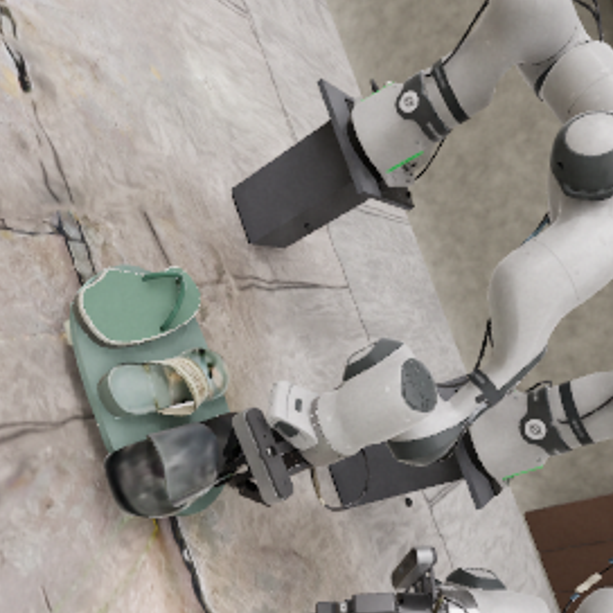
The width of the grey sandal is 3 inches.
